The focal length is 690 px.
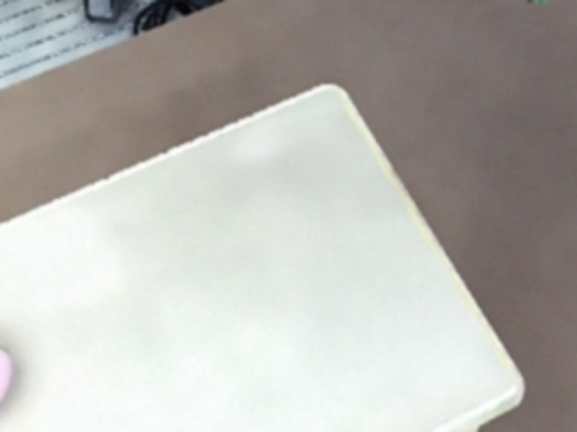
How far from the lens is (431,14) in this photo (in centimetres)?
78.0

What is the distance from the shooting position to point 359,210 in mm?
450

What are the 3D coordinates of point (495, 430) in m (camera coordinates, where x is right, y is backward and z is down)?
(0.177, -0.587, 0.184)

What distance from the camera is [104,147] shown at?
0.73m

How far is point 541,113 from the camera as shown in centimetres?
71.7

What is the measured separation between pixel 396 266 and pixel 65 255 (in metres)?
0.21

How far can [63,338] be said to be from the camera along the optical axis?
1.397 ft

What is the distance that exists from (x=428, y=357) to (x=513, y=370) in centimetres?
4.9

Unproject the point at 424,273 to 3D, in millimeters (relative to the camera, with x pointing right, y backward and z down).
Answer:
(85, -430, 36)

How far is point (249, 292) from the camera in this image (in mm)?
431

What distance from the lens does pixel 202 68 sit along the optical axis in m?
0.77

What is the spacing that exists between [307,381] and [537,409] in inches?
11.19

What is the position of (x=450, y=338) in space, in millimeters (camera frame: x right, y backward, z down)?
(97, -411, 73)

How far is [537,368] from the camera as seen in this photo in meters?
0.61

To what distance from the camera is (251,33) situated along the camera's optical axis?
78.4cm

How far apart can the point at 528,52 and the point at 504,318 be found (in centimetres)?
30.3

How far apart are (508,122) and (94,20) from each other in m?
0.57

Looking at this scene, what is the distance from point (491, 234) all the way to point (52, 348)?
42.0 cm
